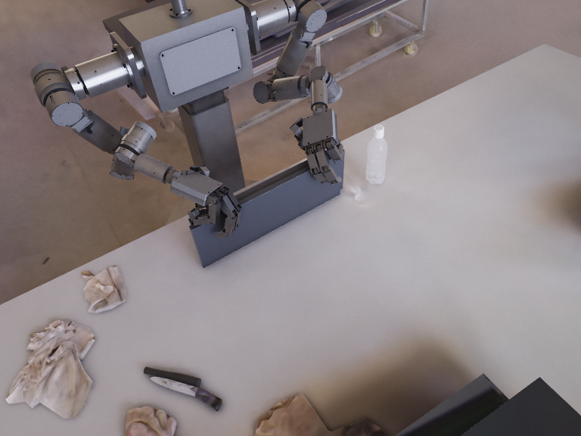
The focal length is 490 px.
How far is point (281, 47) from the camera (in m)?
2.831
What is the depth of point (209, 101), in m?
1.551
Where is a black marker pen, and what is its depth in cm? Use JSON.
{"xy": [166, 374], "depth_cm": 119.0}
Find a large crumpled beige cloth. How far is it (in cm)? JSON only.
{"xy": [61, 389], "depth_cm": 119.6}
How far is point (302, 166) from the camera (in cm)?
144.5
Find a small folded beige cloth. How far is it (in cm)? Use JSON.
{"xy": [101, 299], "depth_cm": 136.8}
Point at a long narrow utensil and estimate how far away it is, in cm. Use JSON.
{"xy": [185, 389], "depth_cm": 116.1}
